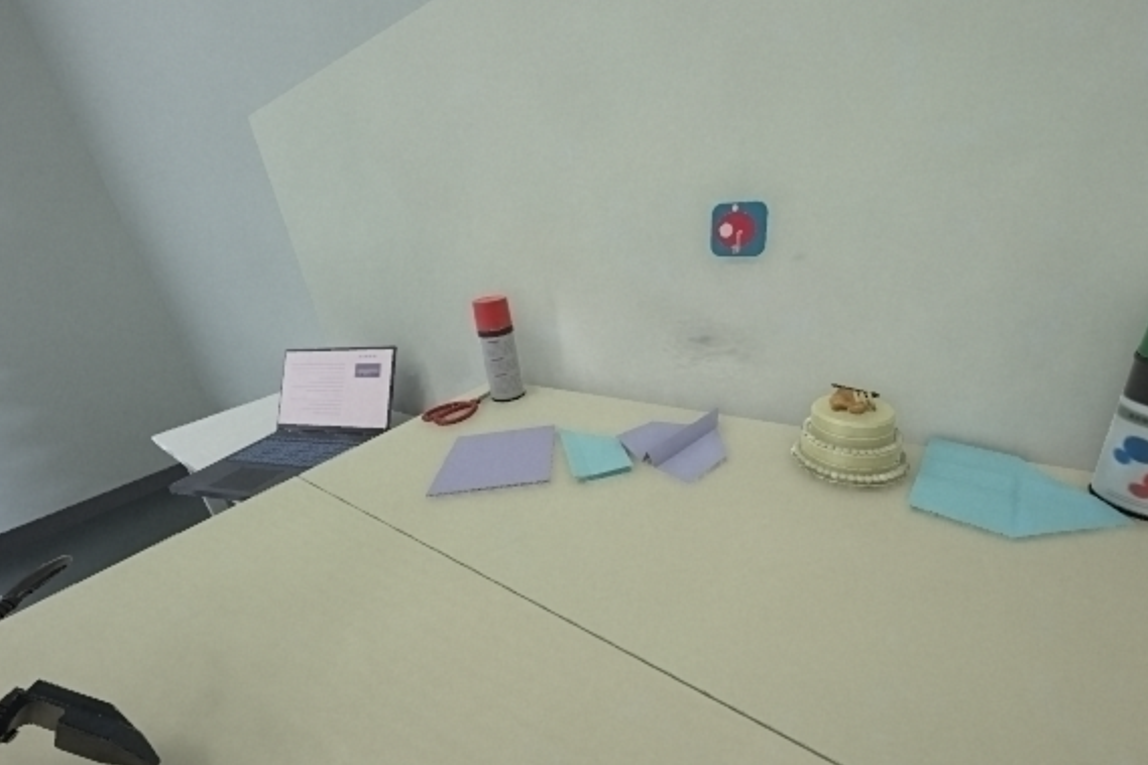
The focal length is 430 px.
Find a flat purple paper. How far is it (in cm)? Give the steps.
Pixel: (505, 463)
Opposite edges: (441, 467), (552, 453)
Span in pixels = sqrt((552 - 441)**2 + (467 - 453)**2) = 112 px
Actual span ~ 14.5 cm
Depth = focal length * actual span / span in pixels = 430 * 14.5 / 112 = 55.7 cm
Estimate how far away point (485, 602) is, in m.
0.36
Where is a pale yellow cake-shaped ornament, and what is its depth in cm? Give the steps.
Pixel: (848, 424)
Opposite edges: (845, 484), (865, 391)
Span in pixels = sqrt((865 - 845)**2 + (484 - 391)**2) = 95 px
Actual span ~ 9.7 cm
Depth = focal length * actual span / span in pixels = 430 * 9.7 / 95 = 43.9 cm
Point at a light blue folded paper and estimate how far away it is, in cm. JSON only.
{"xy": [969, 475], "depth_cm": 42.6}
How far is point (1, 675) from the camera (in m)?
0.35
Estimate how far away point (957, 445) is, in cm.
47.0
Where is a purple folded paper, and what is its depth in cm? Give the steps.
Pixel: (691, 445)
Opposite edges: (639, 459), (721, 442)
Span in pixels = sqrt((721 - 639)**2 + (459 - 442)**2) = 84 px
Actual span ~ 10.6 cm
Depth = focal length * actual span / span in pixels = 430 * 10.6 / 84 = 54.3 cm
